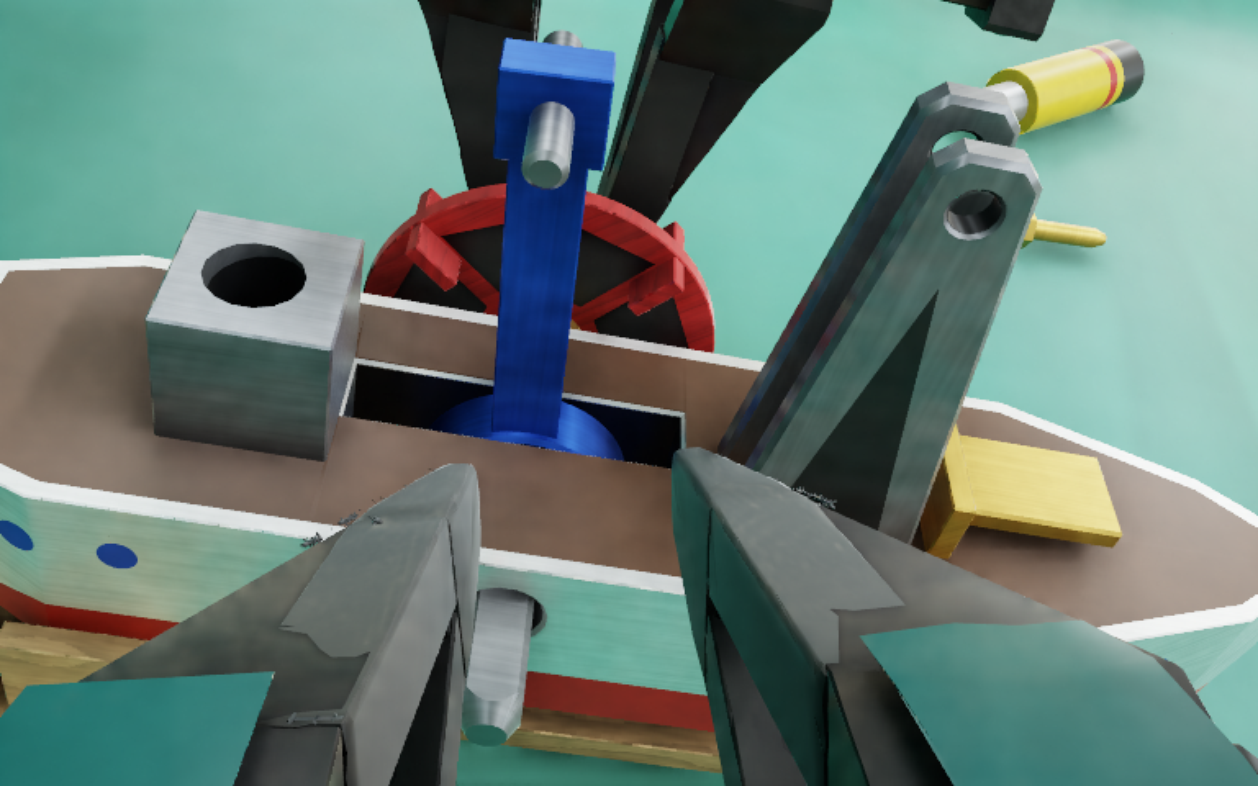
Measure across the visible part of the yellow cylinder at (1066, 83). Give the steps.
Physical size ≈ 2.1 cm
Opposite edges: (1058, 54), (1076, 115)
Size in pixels = √((1076 - 1058)² + (115 - 54)²) = 64 px
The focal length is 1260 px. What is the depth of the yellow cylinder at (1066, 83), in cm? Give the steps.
Depth = focal length × physical size / size in pixels = 1260 × 2.1 / 64 = 41.3 cm
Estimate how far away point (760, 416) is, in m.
0.20
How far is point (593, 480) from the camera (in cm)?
20.3
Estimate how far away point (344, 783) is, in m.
0.08
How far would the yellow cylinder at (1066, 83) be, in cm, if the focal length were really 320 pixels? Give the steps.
Depth = focal length × physical size / size in pixels = 320 × 2.1 / 64 = 10.5 cm
